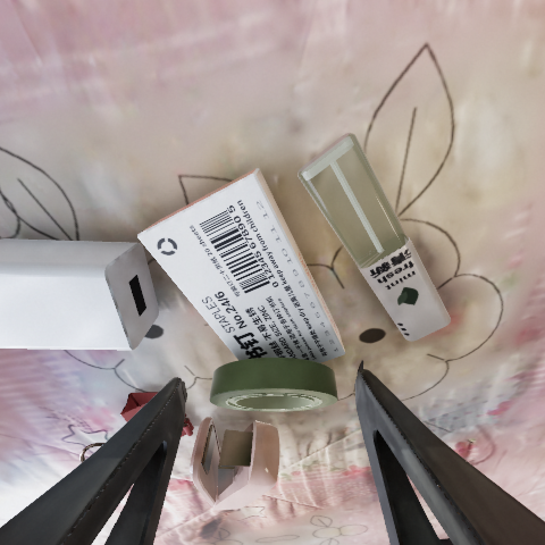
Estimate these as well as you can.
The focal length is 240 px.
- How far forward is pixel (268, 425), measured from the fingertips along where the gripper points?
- 9 millimeters
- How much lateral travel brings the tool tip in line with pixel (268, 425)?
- left: 3 millimeters
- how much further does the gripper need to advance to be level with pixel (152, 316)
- 8 millimeters
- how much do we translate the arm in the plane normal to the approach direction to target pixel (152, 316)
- left: 43 millimeters and up: 28 millimeters
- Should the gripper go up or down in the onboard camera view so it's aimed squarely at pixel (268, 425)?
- down
